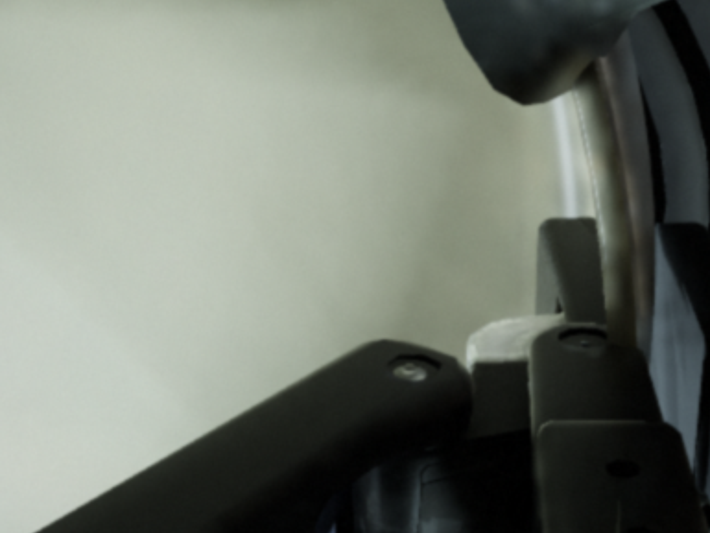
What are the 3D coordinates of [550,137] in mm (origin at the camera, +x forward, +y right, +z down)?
(176, 28, -19)

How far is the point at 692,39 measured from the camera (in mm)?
230

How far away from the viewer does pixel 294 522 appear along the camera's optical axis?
0.10 metres

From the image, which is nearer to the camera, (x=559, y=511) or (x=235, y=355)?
(x=559, y=511)

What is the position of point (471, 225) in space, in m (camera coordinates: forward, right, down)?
(0.188, 0.018, -0.006)

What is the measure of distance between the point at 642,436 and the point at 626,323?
0.02 m

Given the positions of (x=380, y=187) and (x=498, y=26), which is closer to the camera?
(x=498, y=26)

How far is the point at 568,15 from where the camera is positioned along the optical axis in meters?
0.10

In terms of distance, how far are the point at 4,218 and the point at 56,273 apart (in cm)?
1.3

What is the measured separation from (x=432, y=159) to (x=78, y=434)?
92 millimetres

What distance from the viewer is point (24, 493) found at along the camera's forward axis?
0.805 ft

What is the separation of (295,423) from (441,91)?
84 mm

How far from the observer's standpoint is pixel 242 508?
0.10 meters

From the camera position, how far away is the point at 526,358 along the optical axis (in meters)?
0.13

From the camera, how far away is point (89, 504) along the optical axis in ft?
0.33

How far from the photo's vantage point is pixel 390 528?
12.2cm

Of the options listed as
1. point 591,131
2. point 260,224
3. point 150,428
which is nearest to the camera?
point 591,131

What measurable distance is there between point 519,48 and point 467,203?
0.265ft

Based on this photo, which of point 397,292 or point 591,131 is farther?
point 397,292

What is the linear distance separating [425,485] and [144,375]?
0.11 metres

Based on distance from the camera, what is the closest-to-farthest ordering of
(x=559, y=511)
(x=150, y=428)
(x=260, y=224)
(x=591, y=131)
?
(x=559, y=511) < (x=591, y=131) < (x=260, y=224) < (x=150, y=428)

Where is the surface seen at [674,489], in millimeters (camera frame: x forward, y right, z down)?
(93, 24, 17)

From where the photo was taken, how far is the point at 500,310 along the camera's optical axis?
0.19 meters
